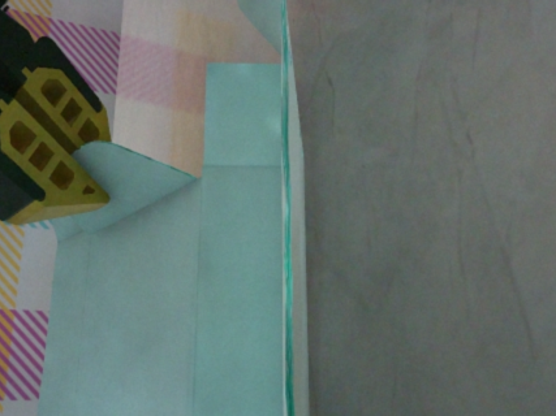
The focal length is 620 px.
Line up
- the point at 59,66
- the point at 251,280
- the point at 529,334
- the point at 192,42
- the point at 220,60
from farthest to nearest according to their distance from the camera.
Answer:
the point at 192,42, the point at 220,60, the point at 59,66, the point at 251,280, the point at 529,334

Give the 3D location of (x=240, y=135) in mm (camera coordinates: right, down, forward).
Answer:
(-15, -29, 249)

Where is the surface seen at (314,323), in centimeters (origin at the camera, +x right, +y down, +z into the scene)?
(1.3, 4.2, 22.6)

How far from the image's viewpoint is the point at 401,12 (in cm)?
20.1

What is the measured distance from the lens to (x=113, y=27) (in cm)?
77.3

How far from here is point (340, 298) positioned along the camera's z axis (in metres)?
0.212

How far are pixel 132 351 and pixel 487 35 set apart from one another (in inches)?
7.19

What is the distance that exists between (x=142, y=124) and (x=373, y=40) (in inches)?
14.63

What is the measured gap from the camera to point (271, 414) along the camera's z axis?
21.5 cm

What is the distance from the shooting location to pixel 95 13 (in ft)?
2.522

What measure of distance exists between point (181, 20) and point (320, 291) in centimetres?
31.5

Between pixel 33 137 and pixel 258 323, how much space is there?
11.4cm

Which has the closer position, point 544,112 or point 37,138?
point 544,112

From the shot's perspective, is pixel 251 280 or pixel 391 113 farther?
pixel 251 280

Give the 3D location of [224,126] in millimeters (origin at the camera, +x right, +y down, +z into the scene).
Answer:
(-21, -33, 249)

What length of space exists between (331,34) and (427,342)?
0.431 feet

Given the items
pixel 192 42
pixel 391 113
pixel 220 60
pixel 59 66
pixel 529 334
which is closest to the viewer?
pixel 529 334

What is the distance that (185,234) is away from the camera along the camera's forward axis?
0.244m

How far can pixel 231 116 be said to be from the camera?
25.0 centimetres

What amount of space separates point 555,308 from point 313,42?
0.530ft

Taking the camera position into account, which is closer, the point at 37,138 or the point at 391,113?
the point at 391,113

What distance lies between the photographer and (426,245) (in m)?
0.174

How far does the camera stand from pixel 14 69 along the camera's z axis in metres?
0.234
